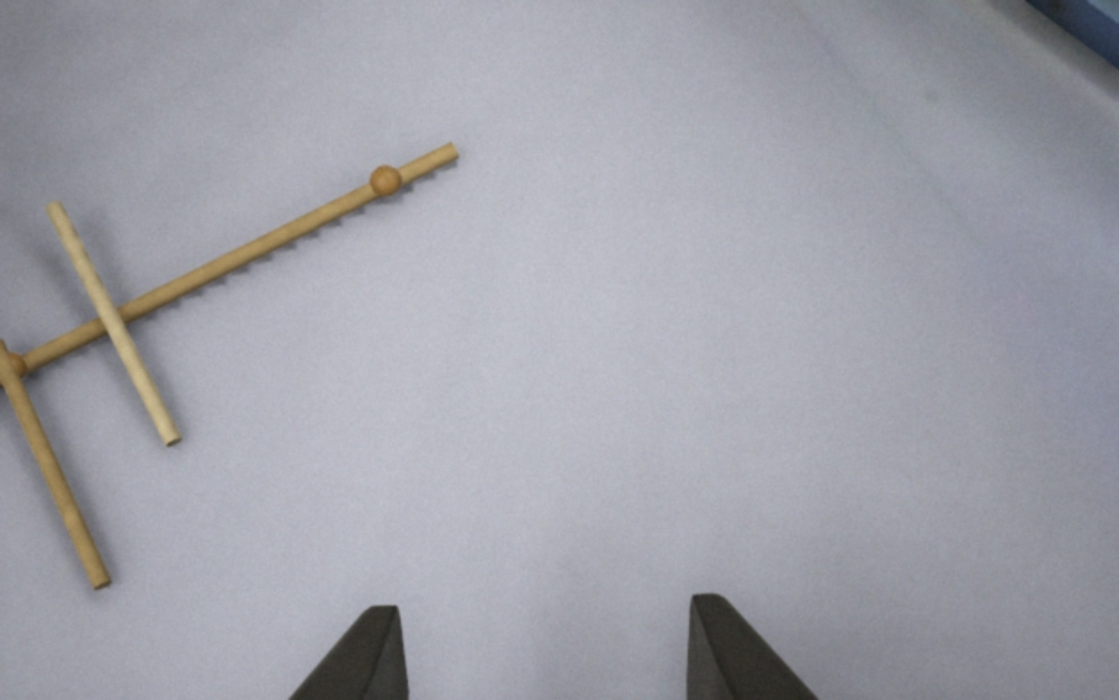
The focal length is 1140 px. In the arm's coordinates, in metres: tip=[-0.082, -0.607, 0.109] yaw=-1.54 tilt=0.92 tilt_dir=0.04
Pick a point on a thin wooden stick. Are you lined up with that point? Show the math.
Thin wooden stick: at (85, 273)
Where the gripper would land if lowered straight down: (555, 689)
Error right in the picture: about -0.066 m
Error up in the picture: about 0.060 m
Picture right, in the arm's axes = (cos(yaw), sin(yaw)) = (cos(-1.54), sin(-1.54)) = (0.031, -1.000)
Picture up, in the arm's axes = (-sin(yaw), cos(yaw)) = (1.000, 0.031)
Move = error right * picture right + error up * picture up = -0.066 * (0.031, -1.000) + 0.060 * (1.000, 0.031) = (0.058, 0.068) m
Goal = tip + move = (-0.082, -0.607) + (0.058, 0.068) = (-0.024, -0.539) m
Distance to move = sqrt(0.058^2 + 0.068^2) = 0.089 m
Lined up (within 0.02 m)? 0.089 >= 0.02, so no
